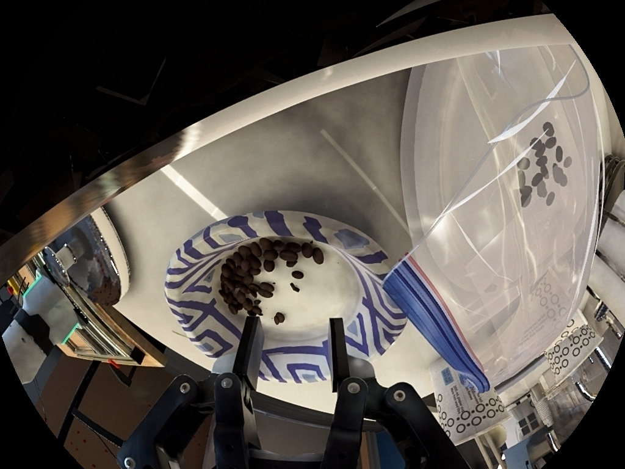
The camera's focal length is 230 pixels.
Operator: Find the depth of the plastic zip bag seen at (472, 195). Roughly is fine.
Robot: around 0.05 m
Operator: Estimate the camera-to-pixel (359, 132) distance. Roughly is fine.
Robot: around 0.11 m
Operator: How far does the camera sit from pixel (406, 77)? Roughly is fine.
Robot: around 0.09 m
